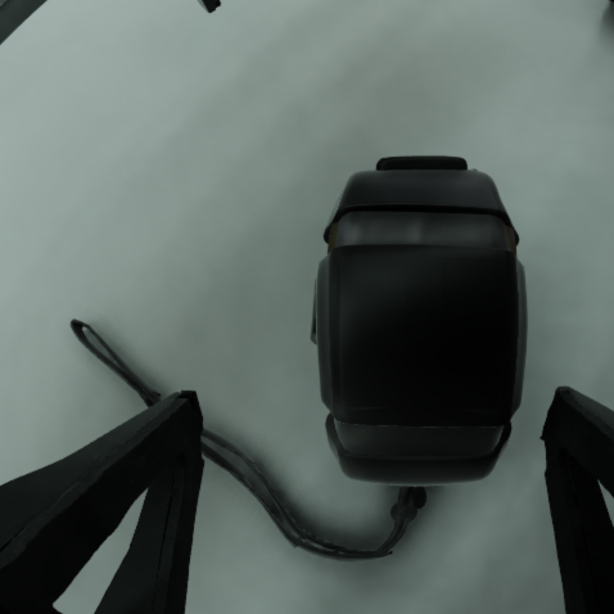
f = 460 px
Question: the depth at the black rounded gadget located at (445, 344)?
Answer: 8.0 cm

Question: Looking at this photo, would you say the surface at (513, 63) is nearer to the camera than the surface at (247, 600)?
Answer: no

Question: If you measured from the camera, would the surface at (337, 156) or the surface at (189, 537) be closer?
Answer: the surface at (189, 537)

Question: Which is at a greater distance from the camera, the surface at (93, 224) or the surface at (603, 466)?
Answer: the surface at (93, 224)

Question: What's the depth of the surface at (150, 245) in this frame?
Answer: 20.0 cm

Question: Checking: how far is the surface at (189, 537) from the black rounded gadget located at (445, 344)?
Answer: 6.7 cm

